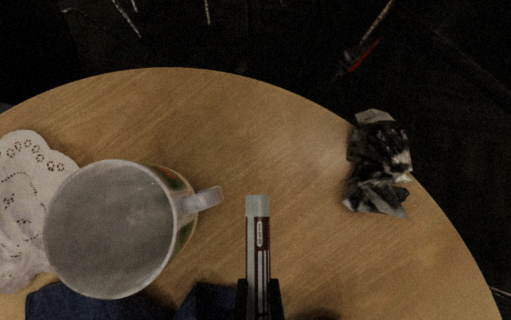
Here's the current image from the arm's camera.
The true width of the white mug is 5 in.
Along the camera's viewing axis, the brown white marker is 4 in out.
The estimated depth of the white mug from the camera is 9 in.
